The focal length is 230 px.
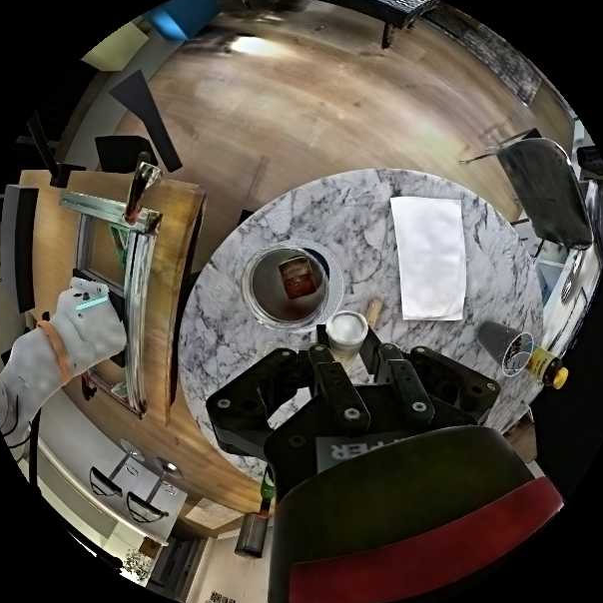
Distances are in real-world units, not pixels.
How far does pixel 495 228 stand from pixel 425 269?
20.6 cm

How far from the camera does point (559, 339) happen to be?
51.1 cm

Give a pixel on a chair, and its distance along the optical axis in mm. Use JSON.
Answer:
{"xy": [528, 188], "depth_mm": 447}

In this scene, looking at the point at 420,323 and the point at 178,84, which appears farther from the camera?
the point at 178,84

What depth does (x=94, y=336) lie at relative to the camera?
289 millimetres

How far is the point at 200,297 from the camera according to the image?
1.421ft

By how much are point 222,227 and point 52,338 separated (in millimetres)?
1031

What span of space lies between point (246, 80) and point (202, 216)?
1.203 m

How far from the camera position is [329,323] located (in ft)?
0.485

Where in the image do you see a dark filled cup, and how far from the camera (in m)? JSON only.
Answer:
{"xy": [513, 347], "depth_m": 0.310}

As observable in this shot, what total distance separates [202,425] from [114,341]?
35.2 centimetres

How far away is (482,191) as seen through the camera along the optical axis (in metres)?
0.924

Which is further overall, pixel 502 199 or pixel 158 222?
pixel 502 199

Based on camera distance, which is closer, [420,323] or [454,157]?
[420,323]

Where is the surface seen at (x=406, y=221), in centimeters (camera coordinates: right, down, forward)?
(18.7, -14.3, 35.8)

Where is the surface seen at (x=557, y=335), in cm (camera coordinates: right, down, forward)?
(108.2, 14.6, 50.8)

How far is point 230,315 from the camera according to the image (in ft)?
1.438

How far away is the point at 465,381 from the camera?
0.083 m

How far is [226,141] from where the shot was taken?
985 mm

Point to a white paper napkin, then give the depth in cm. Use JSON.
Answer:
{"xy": [438, 275], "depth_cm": 37.7}
